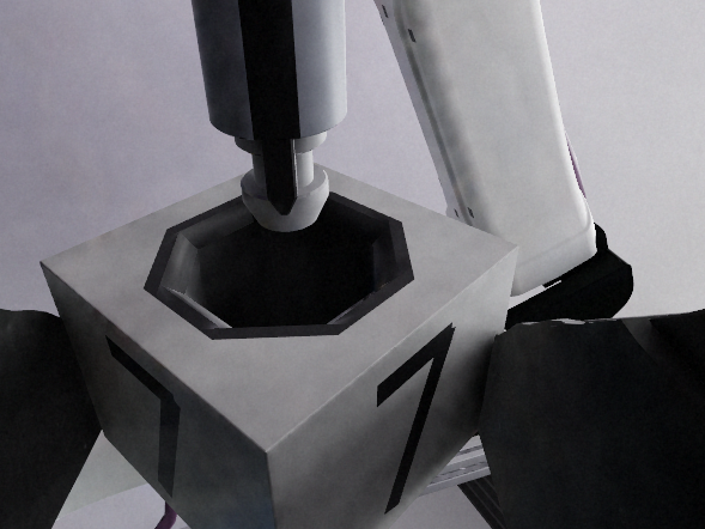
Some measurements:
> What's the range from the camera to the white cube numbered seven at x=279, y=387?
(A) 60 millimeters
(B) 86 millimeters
A
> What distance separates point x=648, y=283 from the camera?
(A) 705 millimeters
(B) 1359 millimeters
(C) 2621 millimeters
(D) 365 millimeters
A
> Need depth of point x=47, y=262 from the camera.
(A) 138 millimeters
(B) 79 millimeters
B
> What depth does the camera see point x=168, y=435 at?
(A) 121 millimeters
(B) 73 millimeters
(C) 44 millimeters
B
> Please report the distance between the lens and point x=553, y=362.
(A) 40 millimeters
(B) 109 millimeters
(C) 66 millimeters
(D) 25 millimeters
C
